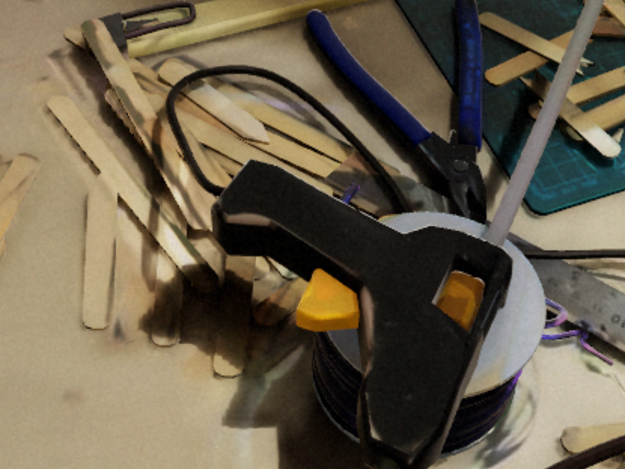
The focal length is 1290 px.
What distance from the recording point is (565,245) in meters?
0.53

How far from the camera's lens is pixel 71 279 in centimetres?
50.8

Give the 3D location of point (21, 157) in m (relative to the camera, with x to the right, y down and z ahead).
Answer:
(-0.115, -0.031, 0.539)

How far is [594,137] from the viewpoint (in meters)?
0.55

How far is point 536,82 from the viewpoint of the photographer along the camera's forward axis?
1.872 feet

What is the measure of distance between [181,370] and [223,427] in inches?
1.14

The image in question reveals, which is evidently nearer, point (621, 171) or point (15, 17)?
point (621, 171)

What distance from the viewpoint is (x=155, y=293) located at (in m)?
0.50

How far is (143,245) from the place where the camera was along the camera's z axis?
20.44 inches

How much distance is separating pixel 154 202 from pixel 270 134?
60 millimetres

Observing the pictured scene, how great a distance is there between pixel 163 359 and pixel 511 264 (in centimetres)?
13.7

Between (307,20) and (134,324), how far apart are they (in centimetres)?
17.4

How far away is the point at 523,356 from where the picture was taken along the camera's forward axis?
437 mm

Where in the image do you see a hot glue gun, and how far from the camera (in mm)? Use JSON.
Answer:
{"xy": [440, 279], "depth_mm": 428}

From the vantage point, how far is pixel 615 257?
514 millimetres

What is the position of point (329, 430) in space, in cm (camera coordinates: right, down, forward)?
(0.6, 7.1, 47.0)
